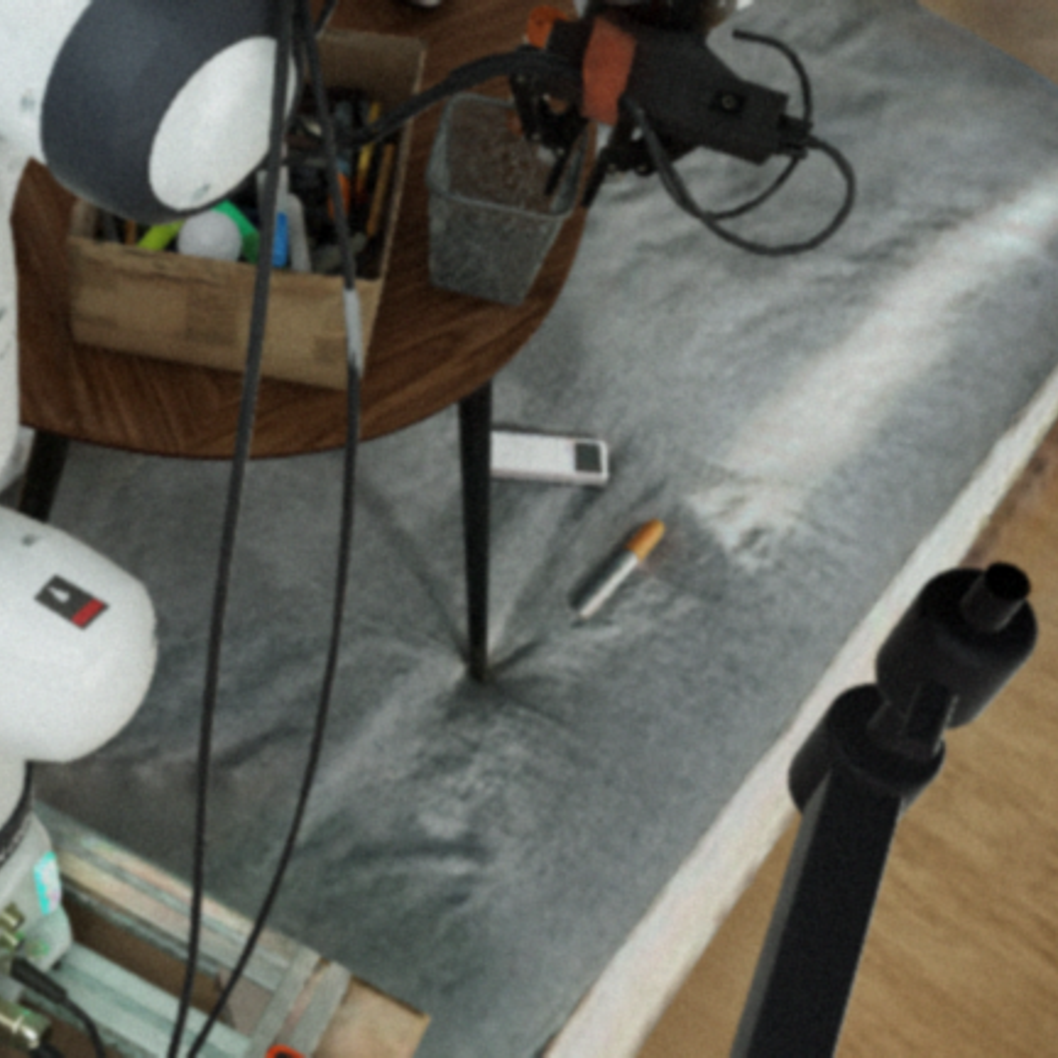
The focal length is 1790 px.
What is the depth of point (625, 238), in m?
1.95
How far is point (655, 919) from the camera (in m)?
1.57
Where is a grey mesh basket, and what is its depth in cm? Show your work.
Pixel: (491, 277)
Edges: (426, 182), (566, 217)
Span in pixels = √((566 - 426)² + (217 - 182)²) = 144 px
Real span ≈ 9.4 cm
Distance from the camera = focal length × real span / span in pixels = 1790 × 9.4 / 144 = 116.8 cm
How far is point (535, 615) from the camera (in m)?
1.69
